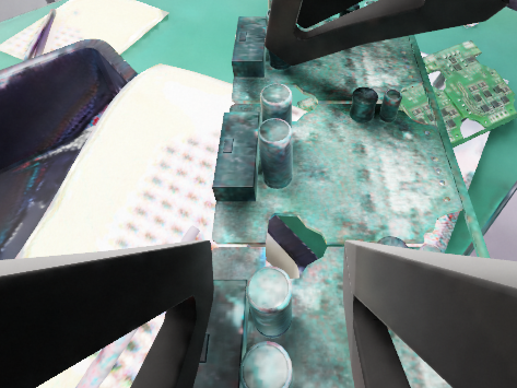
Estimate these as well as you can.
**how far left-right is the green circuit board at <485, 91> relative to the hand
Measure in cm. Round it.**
16 centimeters to the right.

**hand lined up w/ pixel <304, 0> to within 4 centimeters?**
No.

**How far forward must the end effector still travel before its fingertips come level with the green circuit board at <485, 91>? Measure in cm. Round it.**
Around 24 centimeters.

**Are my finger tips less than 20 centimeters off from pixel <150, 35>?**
No.

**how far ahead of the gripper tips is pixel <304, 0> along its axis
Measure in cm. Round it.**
Around 9 centimeters.

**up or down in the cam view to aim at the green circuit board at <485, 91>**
Up.

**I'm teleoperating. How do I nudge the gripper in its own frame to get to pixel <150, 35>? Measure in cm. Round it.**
15 centimeters to the left, 9 centimeters up and 34 centimeters forward.

